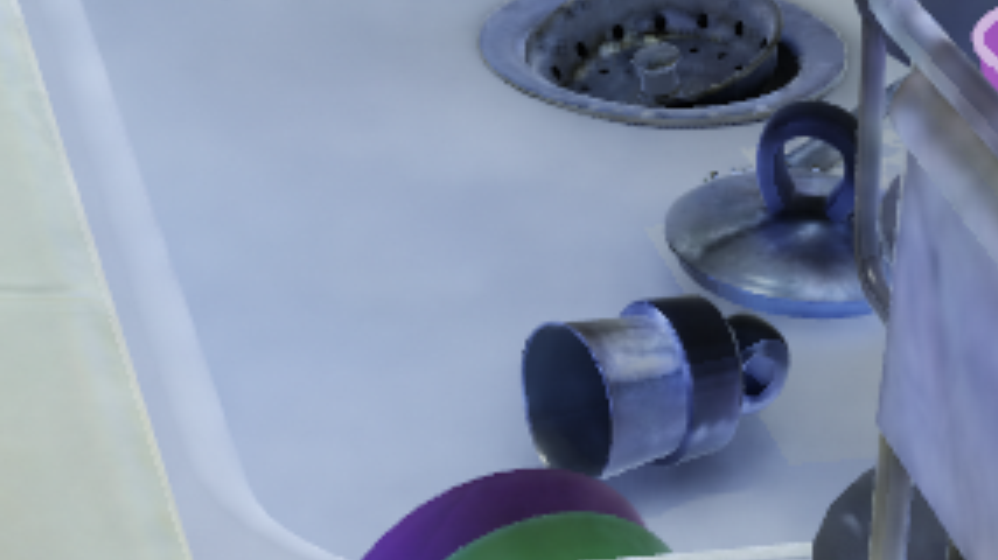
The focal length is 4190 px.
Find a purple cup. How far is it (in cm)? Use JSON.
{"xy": [495, 498], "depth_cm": 84.9}
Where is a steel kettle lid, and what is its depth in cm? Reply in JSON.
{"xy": [761, 218], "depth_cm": 112.5}
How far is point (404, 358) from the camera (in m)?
1.075
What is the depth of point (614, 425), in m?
0.990
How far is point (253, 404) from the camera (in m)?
1.046
